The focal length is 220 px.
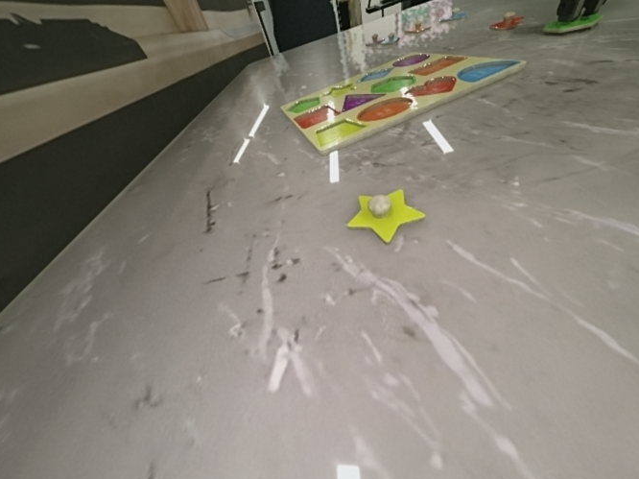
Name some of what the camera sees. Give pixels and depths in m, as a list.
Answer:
- puzzle board (431, 79): 0.235 m

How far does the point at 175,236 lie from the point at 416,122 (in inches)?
9.04

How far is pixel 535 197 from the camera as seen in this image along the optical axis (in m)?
0.11

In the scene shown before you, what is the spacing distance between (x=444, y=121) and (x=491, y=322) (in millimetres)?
173

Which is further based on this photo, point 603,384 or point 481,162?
point 481,162

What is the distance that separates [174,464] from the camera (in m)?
0.08

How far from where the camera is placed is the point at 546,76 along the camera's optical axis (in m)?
0.18

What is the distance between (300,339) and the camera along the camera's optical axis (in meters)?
0.10

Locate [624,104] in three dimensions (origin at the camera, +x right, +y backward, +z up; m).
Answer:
(0.203, -0.135, 0.090)

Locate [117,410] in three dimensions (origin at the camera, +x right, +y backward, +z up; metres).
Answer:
(-0.088, -0.098, -0.074)

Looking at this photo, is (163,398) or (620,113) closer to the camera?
(163,398)

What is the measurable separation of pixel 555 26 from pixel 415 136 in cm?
26.3

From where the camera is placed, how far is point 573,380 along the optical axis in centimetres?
6.4

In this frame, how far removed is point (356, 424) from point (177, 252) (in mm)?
155

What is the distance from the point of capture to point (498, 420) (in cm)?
6.3

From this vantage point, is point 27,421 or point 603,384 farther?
point 27,421

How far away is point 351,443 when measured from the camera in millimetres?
70

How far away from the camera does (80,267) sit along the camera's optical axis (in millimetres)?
184
